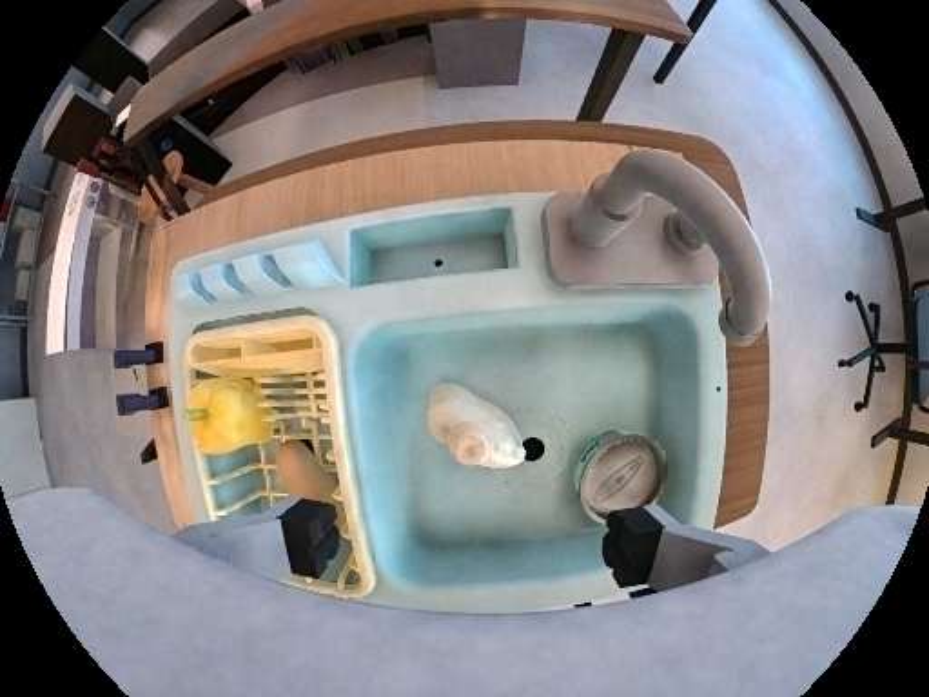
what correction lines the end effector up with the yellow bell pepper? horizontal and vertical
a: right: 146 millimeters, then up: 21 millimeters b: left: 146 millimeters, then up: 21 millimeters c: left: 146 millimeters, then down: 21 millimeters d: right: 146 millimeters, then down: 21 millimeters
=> b
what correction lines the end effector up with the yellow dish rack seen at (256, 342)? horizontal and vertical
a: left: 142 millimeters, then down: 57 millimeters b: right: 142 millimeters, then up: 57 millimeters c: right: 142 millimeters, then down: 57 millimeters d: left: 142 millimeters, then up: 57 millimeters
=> d
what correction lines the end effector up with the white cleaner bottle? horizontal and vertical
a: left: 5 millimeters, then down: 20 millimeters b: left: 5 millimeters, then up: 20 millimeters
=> b
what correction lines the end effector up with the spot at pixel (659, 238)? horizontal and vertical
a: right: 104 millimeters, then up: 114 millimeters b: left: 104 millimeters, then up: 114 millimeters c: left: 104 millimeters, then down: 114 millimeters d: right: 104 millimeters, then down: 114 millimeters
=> a
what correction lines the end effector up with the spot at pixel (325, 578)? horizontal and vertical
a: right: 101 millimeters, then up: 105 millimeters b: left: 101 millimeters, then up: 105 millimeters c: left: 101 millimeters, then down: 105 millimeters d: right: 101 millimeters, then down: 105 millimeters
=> c
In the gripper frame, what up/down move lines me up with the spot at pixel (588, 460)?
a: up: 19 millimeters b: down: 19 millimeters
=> b
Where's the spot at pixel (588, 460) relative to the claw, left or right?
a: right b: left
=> a
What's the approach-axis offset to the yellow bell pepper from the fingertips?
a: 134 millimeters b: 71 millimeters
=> b
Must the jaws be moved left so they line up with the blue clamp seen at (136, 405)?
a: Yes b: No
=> a
